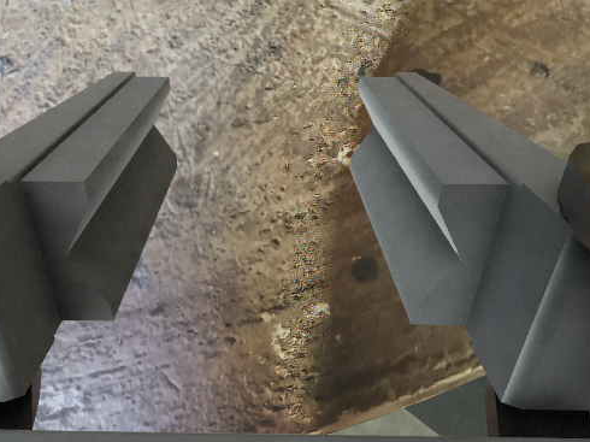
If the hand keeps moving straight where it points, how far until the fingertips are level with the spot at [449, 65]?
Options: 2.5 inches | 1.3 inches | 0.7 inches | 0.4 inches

2.5 inches

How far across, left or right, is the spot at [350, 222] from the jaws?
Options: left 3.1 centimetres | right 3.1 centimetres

right 3.1 centimetres

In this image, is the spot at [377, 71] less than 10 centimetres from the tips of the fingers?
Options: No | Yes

Yes

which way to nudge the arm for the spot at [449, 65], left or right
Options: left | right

right

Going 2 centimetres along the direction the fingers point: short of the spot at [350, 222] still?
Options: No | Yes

Yes

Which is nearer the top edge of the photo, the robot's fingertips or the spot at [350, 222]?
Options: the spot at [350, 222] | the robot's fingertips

the robot's fingertips

